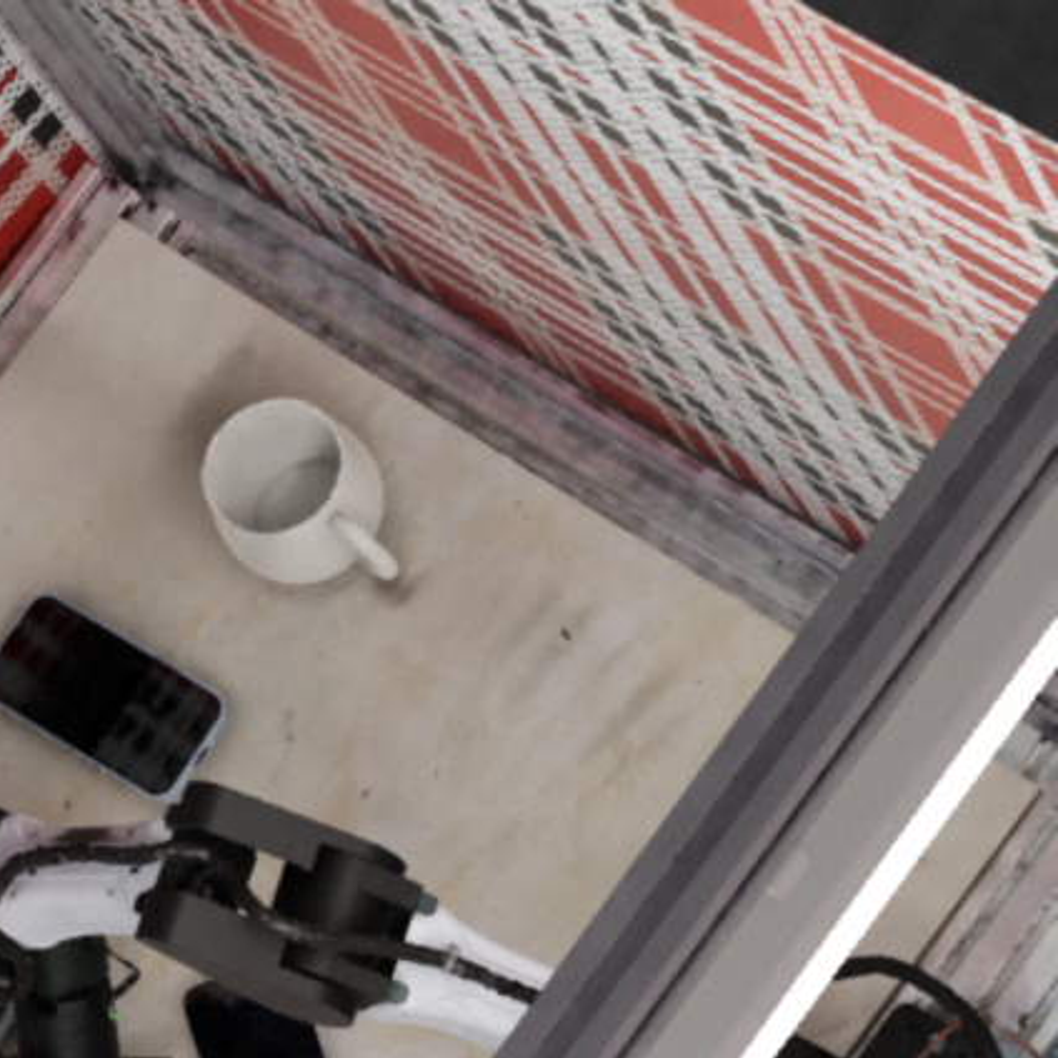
Would the black phone at (113, 709) go between two walls 0.04 meters apart? Write 1 for yes and 0 for no.
0

Can I get the width of the white cup at (331, 491)? Use a full sentence.
The true width of the white cup at (331, 491) is 0.10 meters.

What depth does the camera see the white cup at (331, 491) at? Use a full sentence.
The scene depth at the white cup at (331, 491) is 4.22 meters.

